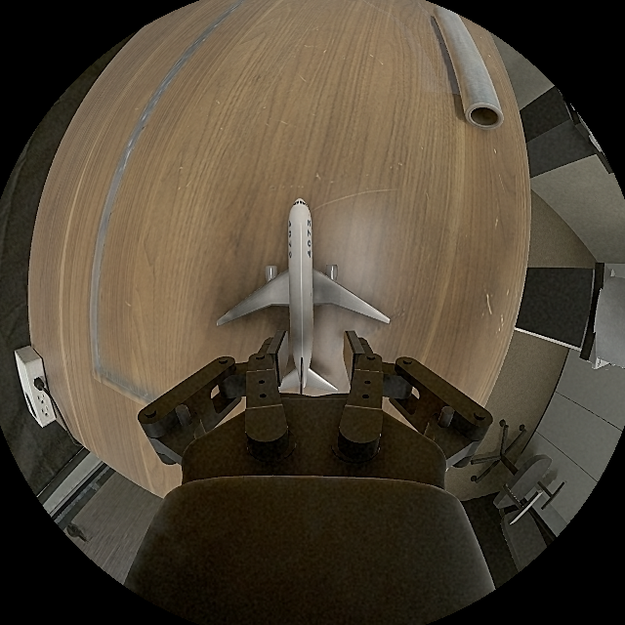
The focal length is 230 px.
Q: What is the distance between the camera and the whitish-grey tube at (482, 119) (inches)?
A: 5.4
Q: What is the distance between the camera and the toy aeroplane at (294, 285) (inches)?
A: 6.0
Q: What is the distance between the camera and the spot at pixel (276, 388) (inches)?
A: 3.2
